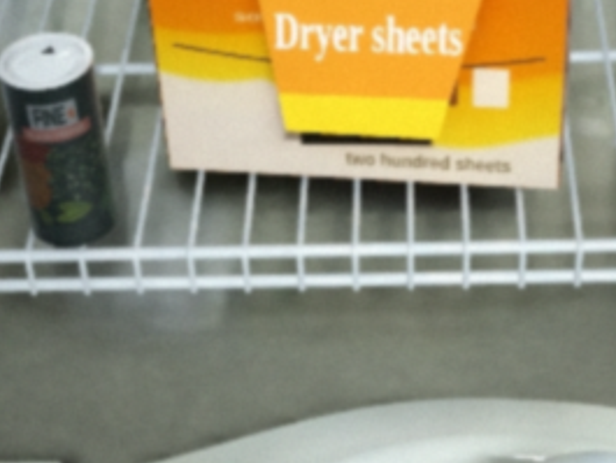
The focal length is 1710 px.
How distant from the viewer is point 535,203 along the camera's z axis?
1.168 metres

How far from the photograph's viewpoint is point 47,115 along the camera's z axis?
0.735 m

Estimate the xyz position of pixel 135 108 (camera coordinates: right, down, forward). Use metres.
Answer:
(-0.114, -0.082, 1.130)

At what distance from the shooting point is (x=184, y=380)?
129.1 cm

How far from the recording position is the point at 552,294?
1220mm

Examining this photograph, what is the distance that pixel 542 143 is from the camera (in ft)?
2.551

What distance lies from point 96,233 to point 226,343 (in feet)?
1.606

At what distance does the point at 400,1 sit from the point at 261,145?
11.4cm

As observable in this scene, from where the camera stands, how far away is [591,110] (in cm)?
111.7

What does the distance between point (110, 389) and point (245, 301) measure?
0.142m

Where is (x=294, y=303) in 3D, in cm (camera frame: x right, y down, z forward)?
(-1.0, 5.2, 123.7)

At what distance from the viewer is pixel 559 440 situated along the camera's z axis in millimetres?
876

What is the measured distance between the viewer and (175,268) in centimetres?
122.0

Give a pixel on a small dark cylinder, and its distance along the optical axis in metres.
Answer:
(59, 201), 0.766 metres

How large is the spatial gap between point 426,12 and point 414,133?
0.053m
